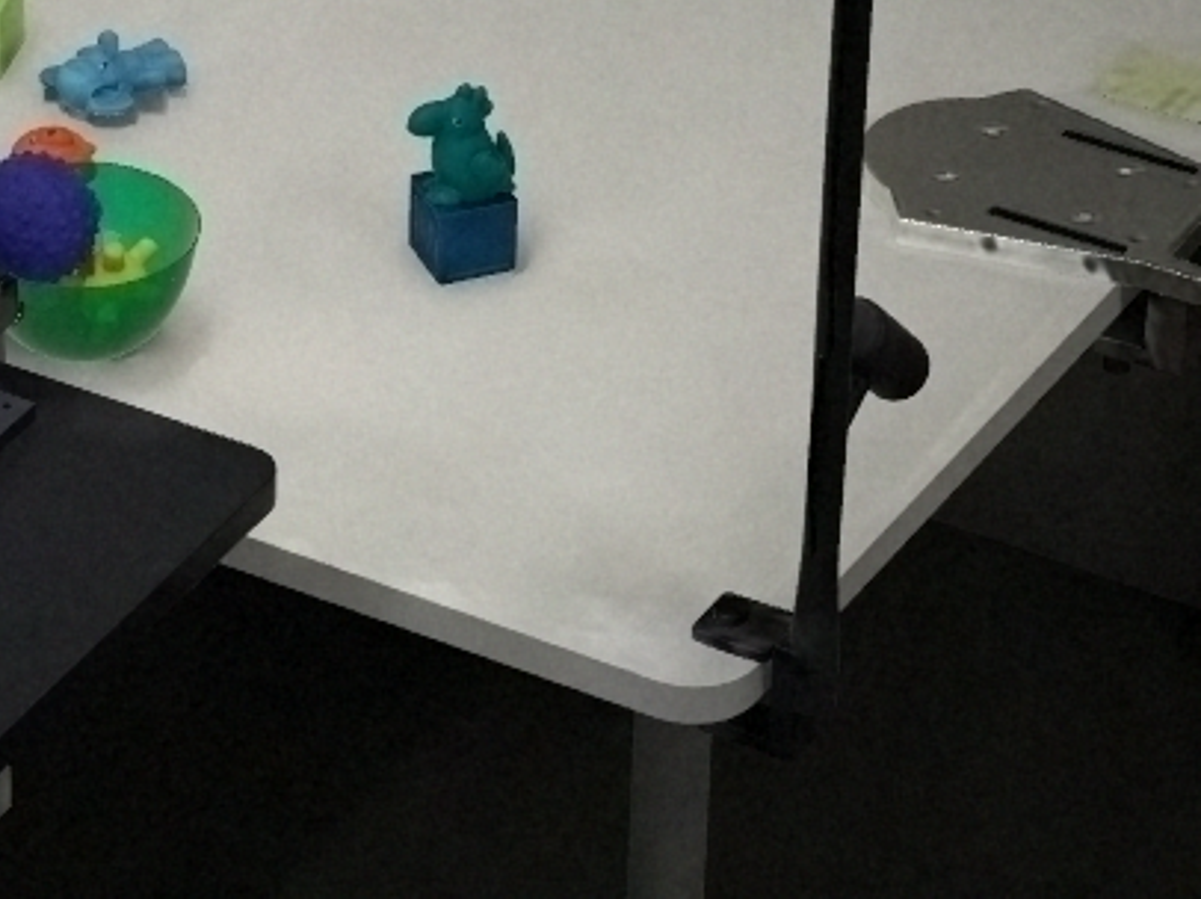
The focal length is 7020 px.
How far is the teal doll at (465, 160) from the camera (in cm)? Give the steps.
Real size ≈ 7.0 cm
Edge pixels: (446, 97), (478, 200)
Apparent size = sqrt((478 - 446)^2 + (200 - 97)^2) = 108 px
Depth = focal length * real size / apparent size = 7020 * 7.0 / 108 = 455.0 cm
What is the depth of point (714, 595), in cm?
421.0
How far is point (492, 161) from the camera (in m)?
4.47
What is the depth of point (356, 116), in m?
4.68
